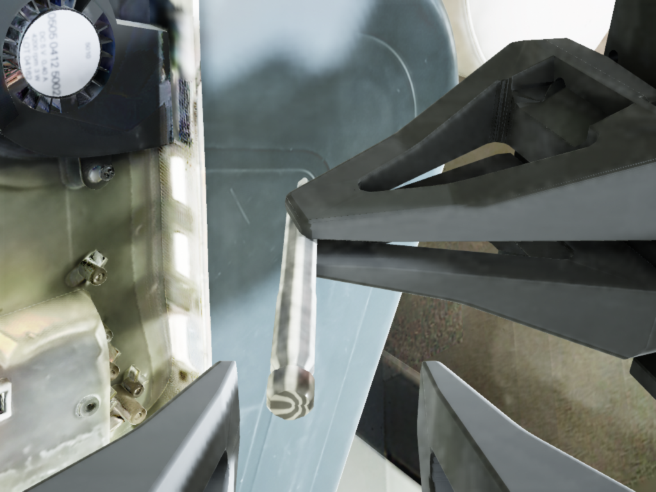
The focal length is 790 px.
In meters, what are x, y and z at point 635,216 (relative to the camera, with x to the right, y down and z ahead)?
(0.060, -0.006, 0.153)

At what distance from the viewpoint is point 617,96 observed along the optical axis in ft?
0.545

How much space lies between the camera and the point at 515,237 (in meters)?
0.157

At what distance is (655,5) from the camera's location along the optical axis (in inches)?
7.39

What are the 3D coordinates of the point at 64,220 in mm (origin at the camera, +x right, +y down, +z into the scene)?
(-72, -7, 216)

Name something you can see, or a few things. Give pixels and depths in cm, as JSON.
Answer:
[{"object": "small silver screwdriver", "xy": [298, 279], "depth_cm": 14.6}]

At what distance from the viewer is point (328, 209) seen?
16.0 cm

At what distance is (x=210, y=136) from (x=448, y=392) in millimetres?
161

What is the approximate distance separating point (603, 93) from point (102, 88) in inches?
4.67

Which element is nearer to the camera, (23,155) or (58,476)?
(58,476)

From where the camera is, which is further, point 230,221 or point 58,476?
point 230,221

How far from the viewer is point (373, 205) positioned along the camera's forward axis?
0.520 ft

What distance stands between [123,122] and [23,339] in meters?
0.064

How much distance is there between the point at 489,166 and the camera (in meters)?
0.207

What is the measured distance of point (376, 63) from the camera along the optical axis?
0.944ft

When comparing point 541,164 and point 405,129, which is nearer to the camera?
point 541,164

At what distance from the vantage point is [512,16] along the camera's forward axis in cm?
88.5

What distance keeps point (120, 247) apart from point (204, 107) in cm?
5.0
